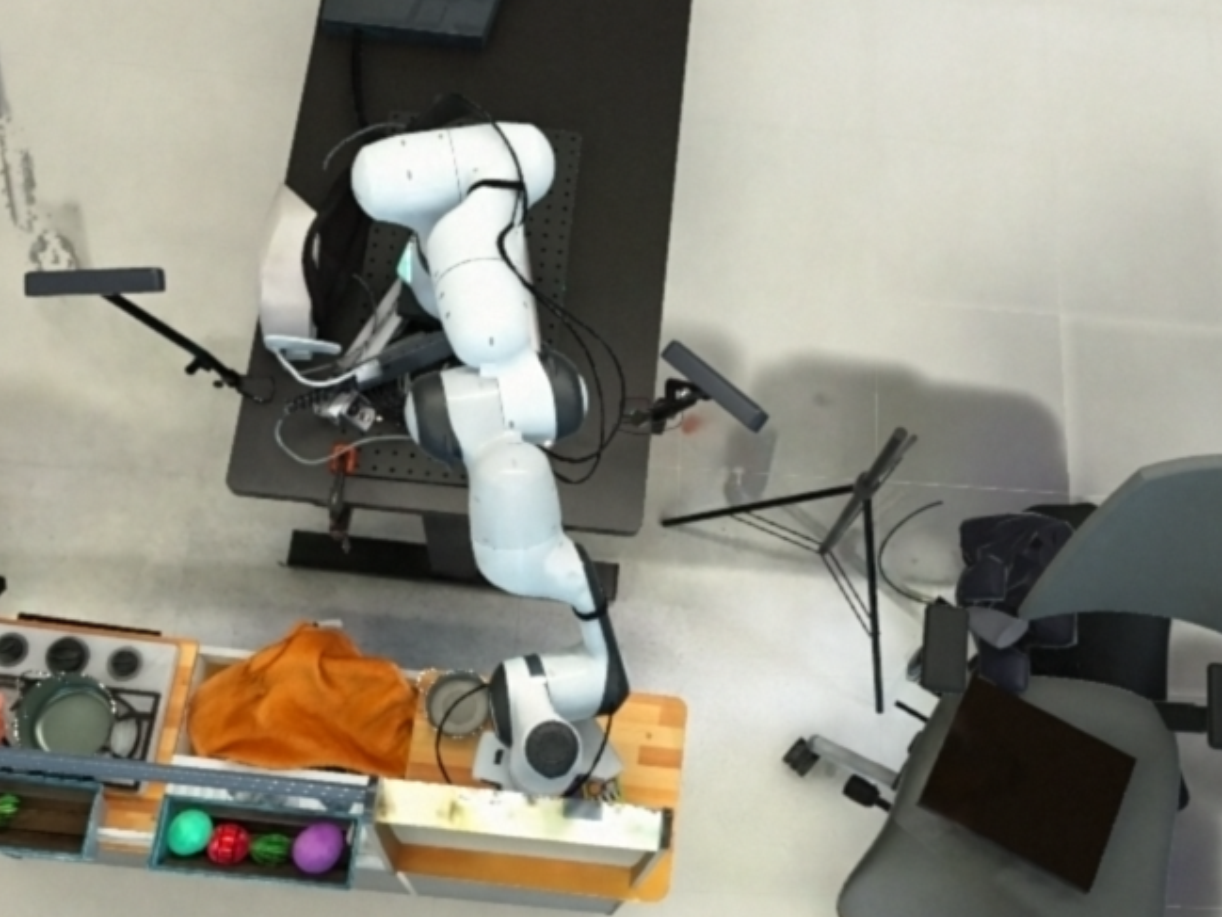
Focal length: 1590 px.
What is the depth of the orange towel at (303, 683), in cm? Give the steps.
Physical size ≈ 22.0 cm
Edge pixels: (297, 768), (308, 623)
Apparent size = √((308 − 297)² + (768 − 623)²) = 145 px
Depth = focal length × physical size ÷ apparent size = 1590 × 22.0 ÷ 145 = 241.2 cm
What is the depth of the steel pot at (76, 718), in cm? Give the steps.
Physical size ≈ 13.6 cm
Edge pixels: (17, 707), (118, 717)
Apparent size = √((118 − 17)² + (717 − 707)²) = 101 px
Depth = focal length × physical size ÷ apparent size = 1590 × 13.6 ÷ 101 = 214.1 cm
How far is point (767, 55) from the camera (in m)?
3.508
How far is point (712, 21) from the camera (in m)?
3.519
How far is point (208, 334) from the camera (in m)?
3.091
